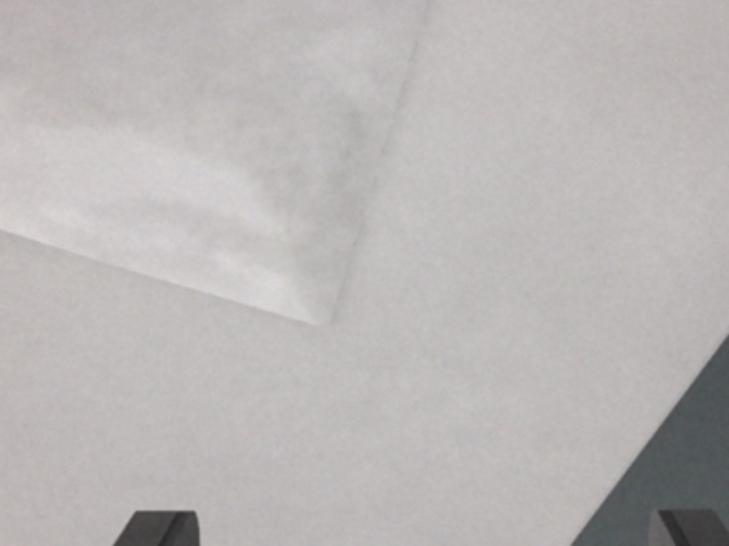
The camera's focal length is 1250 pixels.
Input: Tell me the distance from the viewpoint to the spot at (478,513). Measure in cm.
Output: Roughly 31.3 centimetres.
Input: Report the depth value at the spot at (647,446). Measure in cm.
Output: Roughly 104.2 centimetres.
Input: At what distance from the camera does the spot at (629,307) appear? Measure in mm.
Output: Roughly 302 millimetres.
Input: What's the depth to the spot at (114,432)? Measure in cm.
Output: Roughly 31.6 centimetres.
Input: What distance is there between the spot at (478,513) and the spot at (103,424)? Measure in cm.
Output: Roughly 9.7 centimetres.
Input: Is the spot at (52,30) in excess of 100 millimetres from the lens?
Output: Yes.
